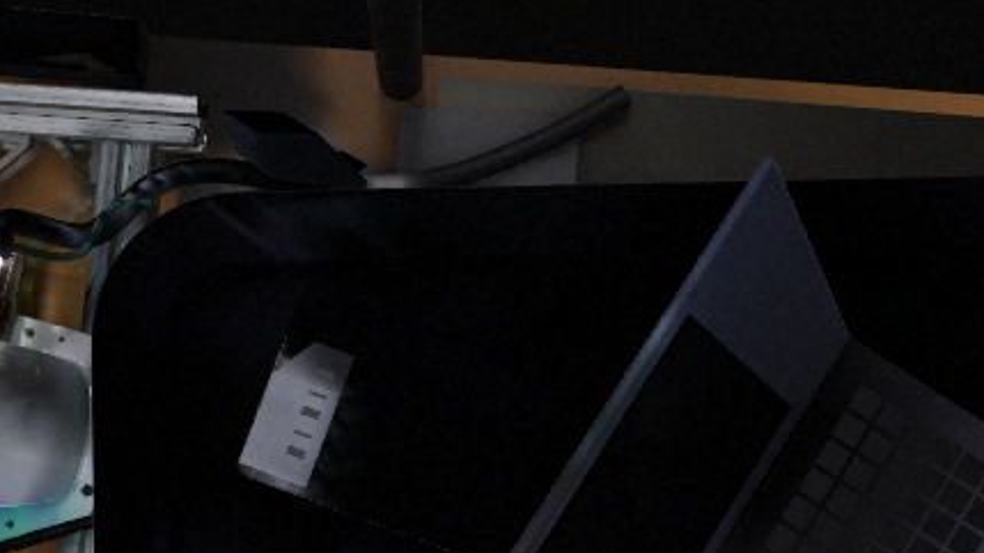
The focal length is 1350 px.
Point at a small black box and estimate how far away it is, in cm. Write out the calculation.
Position in the image: (469, 421)
Endpoints: (268, 374), (532, 471)
Span in the image = sqrt((532 - 268)**2 + (471 - 374)**2) = 281 px
True span ~ 15.4 cm
Depth = focal length * true span / span in the image = 1350 * 15.4 / 281 = 74.0 cm
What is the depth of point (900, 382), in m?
0.792
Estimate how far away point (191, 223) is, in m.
0.778
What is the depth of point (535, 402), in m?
0.746
